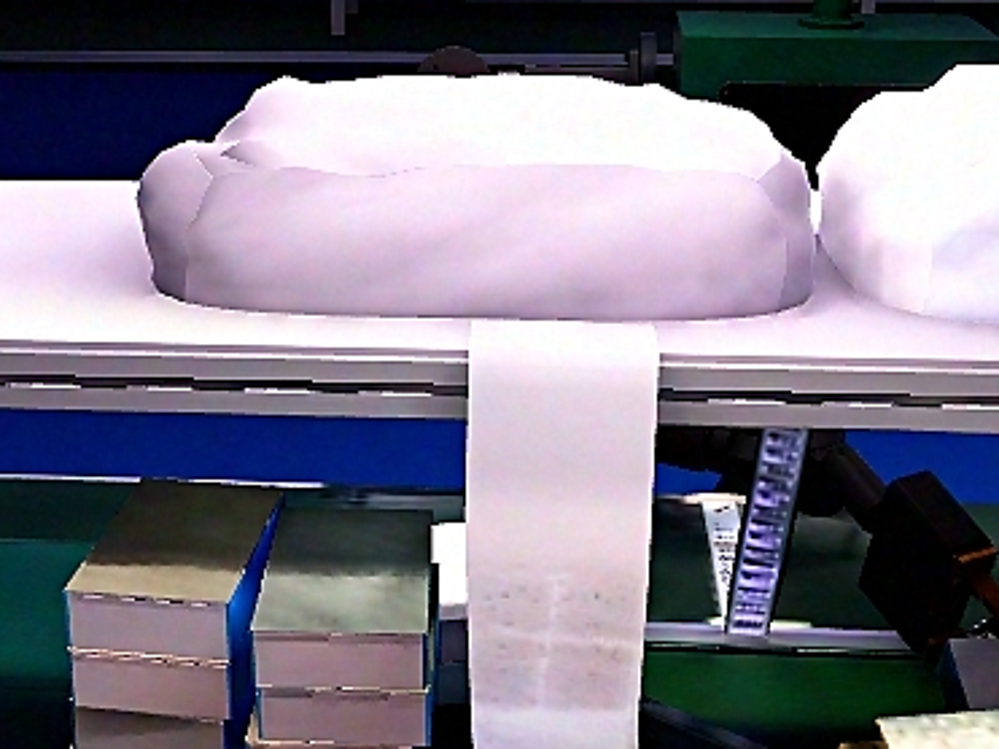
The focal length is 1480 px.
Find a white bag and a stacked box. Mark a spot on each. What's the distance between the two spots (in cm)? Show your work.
White bag: at (289, 181), depth ≈ 90.3 cm
Stacked box: at (332, 607), depth ≈ 94.4 cm
Difference across the image ≈ 26.5 cm
Depth difference = 94.4 - 90.3 = 4.1 cm
Straight-line distance = √(difference across the image² + depth difference²) = √(26.5² + 4.1²) = 26.8 cm
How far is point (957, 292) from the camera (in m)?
0.896
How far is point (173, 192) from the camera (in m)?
0.933
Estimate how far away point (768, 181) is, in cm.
89.7
